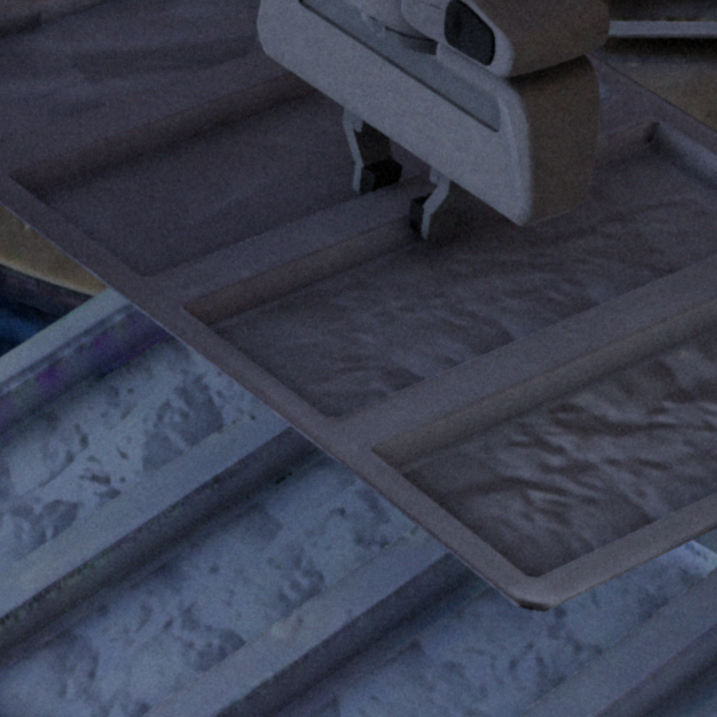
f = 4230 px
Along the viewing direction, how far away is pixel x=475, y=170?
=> 1.95 m
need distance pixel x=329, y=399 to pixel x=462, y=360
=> 0.07 m
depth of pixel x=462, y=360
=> 1.93 m
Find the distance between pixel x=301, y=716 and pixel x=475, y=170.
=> 0.27 m
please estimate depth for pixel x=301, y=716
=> 1.98 m
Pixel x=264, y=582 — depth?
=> 2.06 m
